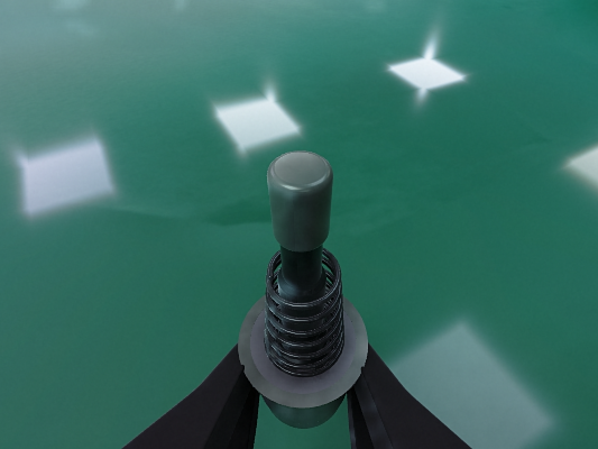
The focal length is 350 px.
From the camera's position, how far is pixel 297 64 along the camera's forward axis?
0.398m

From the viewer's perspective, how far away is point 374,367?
0.078m

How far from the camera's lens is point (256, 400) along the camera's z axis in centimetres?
9.5

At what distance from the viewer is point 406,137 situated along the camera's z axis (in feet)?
0.996

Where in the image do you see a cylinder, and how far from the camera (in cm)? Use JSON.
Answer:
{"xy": [310, 218], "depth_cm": 4.7}

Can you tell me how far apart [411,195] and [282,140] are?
0.118 m

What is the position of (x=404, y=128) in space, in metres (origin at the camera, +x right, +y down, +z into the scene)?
(0.095, -0.086, 0.313)

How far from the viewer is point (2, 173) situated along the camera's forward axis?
272 millimetres

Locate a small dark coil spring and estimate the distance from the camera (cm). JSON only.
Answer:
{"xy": [272, 354], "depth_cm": 7.7}

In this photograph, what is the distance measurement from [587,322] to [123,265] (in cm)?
26.5

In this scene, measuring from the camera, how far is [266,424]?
15.7cm

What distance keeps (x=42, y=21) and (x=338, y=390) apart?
0.619 meters

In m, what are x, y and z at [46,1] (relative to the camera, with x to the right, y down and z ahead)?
(-0.377, -0.333, 0.536)

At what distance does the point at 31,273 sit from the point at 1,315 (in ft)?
0.090

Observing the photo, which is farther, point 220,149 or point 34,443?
point 220,149

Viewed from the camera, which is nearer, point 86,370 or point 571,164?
point 86,370

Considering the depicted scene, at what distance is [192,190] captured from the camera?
10.20 inches

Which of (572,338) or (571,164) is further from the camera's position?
(571,164)

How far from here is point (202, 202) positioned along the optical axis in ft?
0.822
